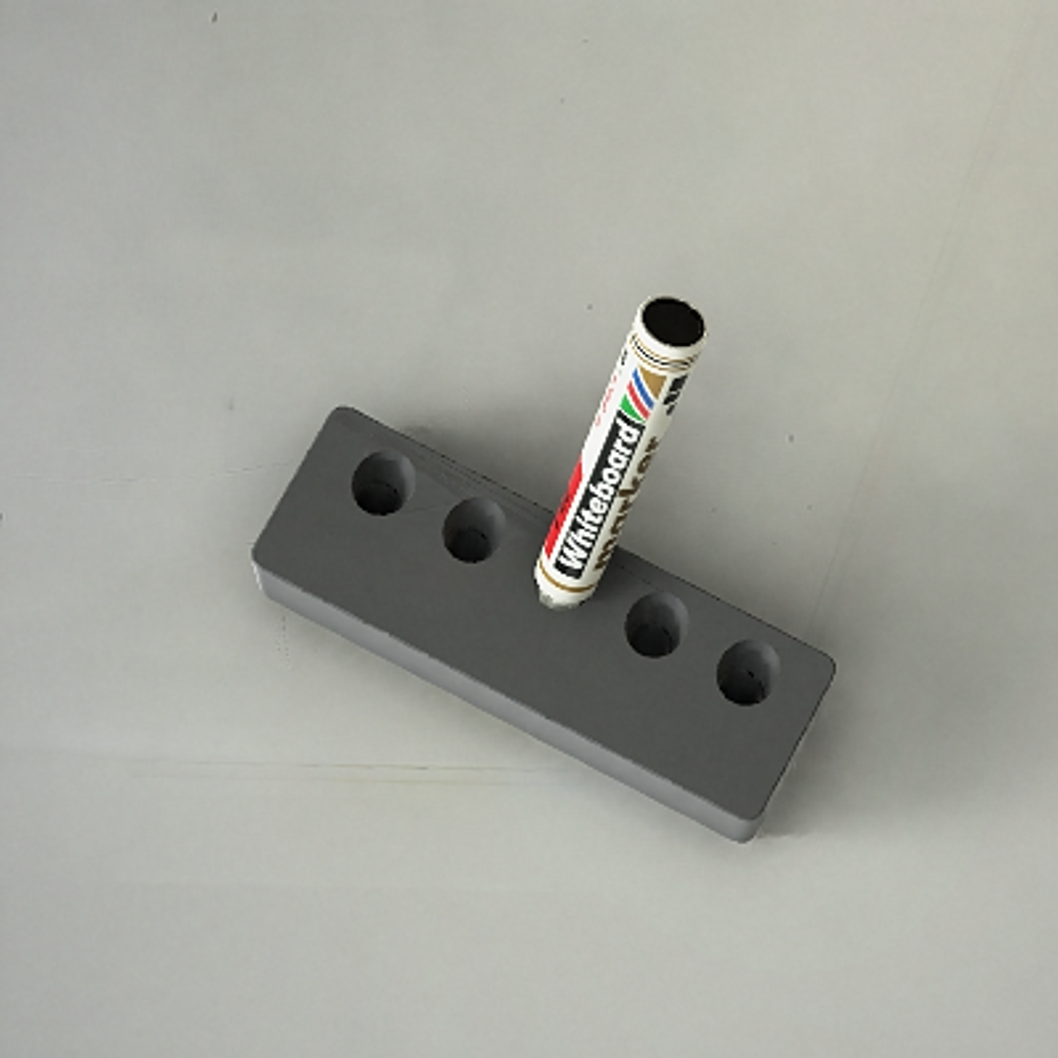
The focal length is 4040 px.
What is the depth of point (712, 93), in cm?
109.2
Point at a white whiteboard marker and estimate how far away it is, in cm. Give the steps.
Location: (630, 403)
Opposite edges: (587, 441), (648, 465)
Apparent span = √((648 − 587)² + (465 − 441)²) = 66 px
Physical span ≈ 1.6 cm
Distance from the camera = focal length × physical span ÷ apparent span = 4040 × 1.6 ÷ 66 = 97.9 cm
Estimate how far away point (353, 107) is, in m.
1.084
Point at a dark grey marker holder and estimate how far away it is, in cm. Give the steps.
Location: (382, 517)
Opposite edges: (286, 490), (796, 756)
Apparent span = √((796 − 286)² + (756 − 490)²) = 575 px
Physical span ≈ 14.6 cm
Distance from the camera = focal length × physical span ÷ apparent span = 4040 × 14.6 ÷ 575 = 102.6 cm
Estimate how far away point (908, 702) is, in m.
1.056
